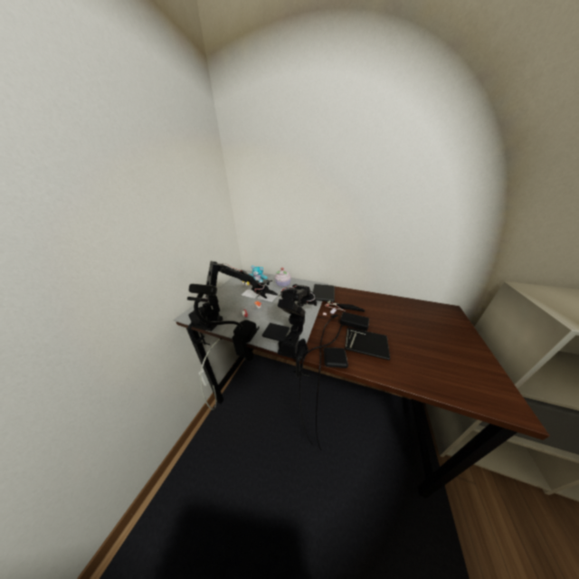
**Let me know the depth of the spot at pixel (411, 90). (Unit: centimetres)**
60.7

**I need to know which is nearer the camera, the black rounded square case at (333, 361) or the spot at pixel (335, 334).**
black rounded square case at (333, 361)

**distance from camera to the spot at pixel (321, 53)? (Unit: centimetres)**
64.3

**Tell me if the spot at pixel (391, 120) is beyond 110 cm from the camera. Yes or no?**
No.

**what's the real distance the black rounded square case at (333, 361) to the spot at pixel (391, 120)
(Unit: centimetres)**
88.3

